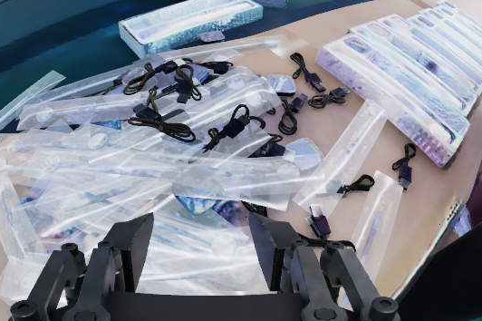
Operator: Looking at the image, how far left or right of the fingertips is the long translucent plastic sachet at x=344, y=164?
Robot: right: 16.6cm
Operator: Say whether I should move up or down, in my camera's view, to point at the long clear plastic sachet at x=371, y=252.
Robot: down
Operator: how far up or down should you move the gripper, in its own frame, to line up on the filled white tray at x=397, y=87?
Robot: up: 9.8cm
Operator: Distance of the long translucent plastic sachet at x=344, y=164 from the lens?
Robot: 31.7cm
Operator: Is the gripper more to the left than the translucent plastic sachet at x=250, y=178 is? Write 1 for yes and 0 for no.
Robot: 1
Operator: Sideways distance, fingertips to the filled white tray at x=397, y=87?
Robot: right: 29.8cm
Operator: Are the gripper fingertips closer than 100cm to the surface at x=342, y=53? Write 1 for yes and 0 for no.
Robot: 1
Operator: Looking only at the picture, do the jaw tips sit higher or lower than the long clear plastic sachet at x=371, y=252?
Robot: higher
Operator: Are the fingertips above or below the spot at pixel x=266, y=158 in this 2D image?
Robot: below
